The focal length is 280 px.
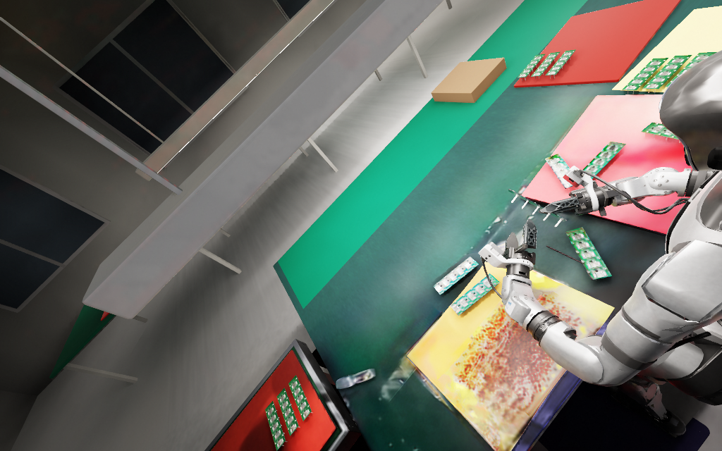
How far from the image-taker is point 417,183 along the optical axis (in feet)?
4.25

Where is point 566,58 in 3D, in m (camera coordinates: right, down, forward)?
(0.871, -0.710, 1.171)

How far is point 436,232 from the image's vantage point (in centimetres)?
106.7

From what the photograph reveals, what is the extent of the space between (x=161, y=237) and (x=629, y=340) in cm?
60.6

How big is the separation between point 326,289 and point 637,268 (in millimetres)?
1003

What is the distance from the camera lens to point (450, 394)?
0.71m

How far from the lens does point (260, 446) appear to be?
0.97 metres

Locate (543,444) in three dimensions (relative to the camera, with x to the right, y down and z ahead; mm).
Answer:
(718, 860, 1085)

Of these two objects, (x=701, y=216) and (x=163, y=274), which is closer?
(x=163, y=274)

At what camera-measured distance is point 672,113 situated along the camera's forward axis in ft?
1.00

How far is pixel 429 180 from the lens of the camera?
1.26 m

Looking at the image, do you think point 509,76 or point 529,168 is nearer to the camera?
point 529,168

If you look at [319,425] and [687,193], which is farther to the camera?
[319,425]

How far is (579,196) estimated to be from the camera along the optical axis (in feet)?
2.17

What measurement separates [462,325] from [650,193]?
53.6 centimetres

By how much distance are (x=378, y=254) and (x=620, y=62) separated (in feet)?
3.83

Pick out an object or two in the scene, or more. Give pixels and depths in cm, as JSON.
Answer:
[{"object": "board", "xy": [283, 395], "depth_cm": 101.0}, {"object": "carton", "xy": [474, 75], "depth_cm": 145.3}]

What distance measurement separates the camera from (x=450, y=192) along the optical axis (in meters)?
1.15
